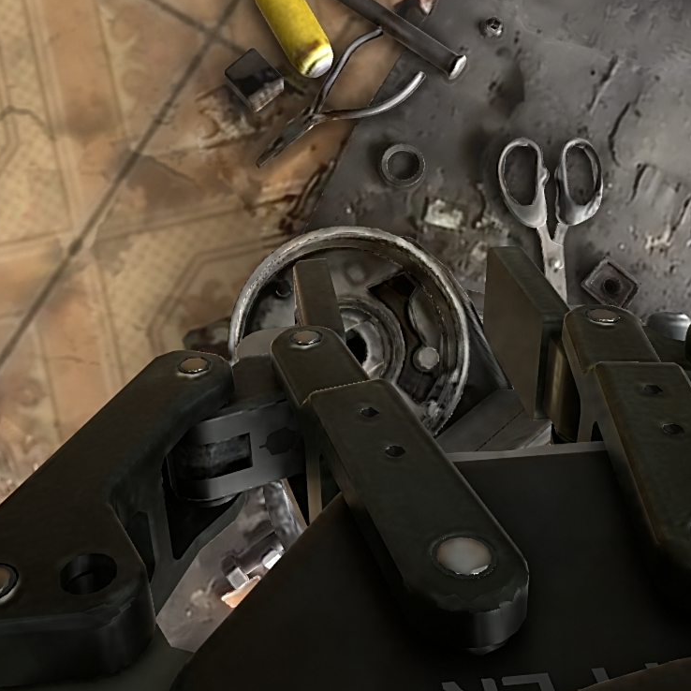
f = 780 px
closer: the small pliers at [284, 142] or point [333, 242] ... Point [333, 242]
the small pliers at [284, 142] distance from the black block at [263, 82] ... 1.4 inches
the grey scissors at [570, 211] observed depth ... 18.5 inches
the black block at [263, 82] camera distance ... 18.1 inches
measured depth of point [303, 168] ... 18.8 inches
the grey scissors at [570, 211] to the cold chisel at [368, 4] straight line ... 6.8 inches
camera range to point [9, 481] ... 18.1 inches
